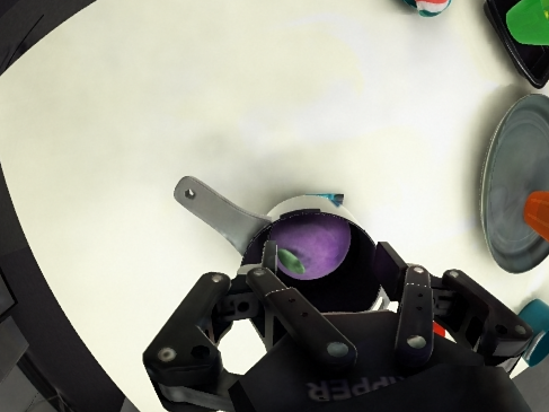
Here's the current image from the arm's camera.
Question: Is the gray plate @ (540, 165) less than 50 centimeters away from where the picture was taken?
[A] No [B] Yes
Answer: [B]

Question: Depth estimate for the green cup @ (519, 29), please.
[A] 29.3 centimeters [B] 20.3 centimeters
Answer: [B]

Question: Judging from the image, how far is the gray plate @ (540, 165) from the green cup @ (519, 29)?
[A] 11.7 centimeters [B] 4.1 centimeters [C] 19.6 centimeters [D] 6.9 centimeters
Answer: [C]

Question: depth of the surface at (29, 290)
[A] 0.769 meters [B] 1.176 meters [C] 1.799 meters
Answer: [B]

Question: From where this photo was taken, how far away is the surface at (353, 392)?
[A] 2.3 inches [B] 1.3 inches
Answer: [A]

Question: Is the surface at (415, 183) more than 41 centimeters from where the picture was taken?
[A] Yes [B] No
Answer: [B]

